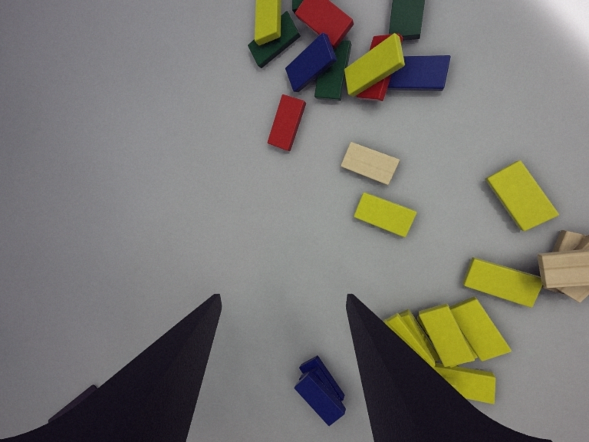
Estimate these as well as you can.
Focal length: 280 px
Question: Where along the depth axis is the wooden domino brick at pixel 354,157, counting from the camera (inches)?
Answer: 8.5 inches or so.

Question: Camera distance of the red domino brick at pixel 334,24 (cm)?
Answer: The red domino brick at pixel 334,24 sits about 20.4 centimetres away.

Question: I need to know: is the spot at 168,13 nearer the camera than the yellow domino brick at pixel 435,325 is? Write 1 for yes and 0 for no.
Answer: 0

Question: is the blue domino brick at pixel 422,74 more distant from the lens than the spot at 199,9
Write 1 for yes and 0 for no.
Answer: 0

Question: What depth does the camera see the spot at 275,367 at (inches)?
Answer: Around 10.9 inches.

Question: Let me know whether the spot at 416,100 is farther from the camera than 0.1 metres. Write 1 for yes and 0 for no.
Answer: 1

